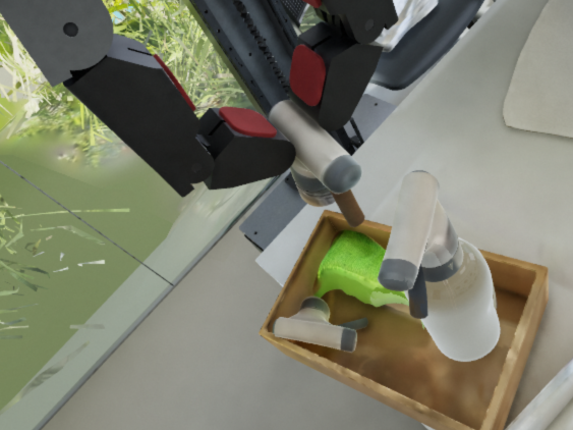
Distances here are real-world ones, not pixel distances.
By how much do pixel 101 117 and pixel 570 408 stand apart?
1.303 feet

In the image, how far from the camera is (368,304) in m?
0.544

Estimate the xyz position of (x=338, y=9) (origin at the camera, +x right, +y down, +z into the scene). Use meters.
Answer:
(0.027, -0.106, 0.263)

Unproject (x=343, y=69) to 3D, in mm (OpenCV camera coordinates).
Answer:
(32, -82, 289)

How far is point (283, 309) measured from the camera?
0.526 m

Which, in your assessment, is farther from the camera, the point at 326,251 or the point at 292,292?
the point at 326,251

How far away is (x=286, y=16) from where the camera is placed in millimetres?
932

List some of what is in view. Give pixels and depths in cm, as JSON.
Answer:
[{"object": "spray bottle", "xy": [471, 322], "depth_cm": 38.9}, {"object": "basket", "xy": [554, 399], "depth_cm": 38.0}]

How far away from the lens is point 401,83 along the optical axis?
1.340 m

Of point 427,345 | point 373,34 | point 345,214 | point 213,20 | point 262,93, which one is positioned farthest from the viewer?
point 262,93

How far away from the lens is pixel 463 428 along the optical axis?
0.387 meters

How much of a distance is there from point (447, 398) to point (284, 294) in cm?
18.2

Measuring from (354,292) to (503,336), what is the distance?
14.4cm

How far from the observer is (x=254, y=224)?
1320mm

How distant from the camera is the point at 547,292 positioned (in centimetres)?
45.7

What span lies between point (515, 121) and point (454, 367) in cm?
29.9

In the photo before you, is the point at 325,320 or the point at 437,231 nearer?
the point at 437,231

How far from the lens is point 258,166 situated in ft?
0.986
